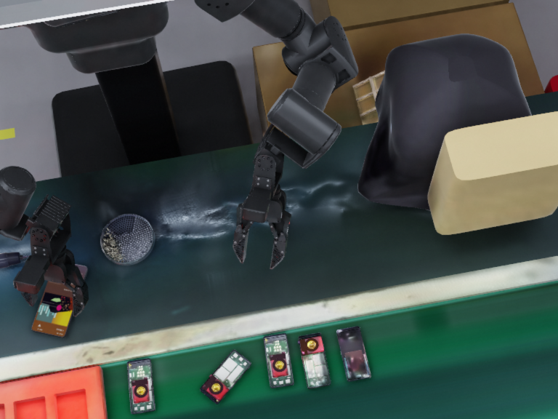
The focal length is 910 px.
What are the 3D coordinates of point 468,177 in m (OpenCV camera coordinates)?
(0.350, -0.060, 1.681)

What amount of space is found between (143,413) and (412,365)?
56.5cm

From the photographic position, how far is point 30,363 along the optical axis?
75.03 inches

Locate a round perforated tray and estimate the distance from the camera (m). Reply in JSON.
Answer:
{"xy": [131, 226], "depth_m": 2.021}

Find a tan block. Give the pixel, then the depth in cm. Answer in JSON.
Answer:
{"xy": [492, 187], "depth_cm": 173.5}

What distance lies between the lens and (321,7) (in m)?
2.92

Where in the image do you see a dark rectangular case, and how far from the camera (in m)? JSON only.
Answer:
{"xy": [357, 370], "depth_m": 1.887}

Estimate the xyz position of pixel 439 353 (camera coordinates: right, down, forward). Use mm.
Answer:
(336, 302, 1905)

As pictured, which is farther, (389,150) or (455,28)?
(455,28)

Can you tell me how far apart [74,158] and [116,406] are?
99.6 centimetres

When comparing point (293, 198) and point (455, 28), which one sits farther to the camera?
point (455, 28)

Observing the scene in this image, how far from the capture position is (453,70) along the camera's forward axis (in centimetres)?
179.7

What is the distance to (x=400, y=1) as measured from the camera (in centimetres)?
275.7

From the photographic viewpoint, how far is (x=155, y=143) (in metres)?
2.49

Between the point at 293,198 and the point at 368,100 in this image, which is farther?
the point at 368,100

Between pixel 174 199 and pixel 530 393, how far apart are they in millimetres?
874

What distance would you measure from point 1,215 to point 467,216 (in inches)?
36.09

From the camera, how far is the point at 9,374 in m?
1.90

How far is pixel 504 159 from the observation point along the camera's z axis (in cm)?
169.4

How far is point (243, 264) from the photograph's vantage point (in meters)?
1.99
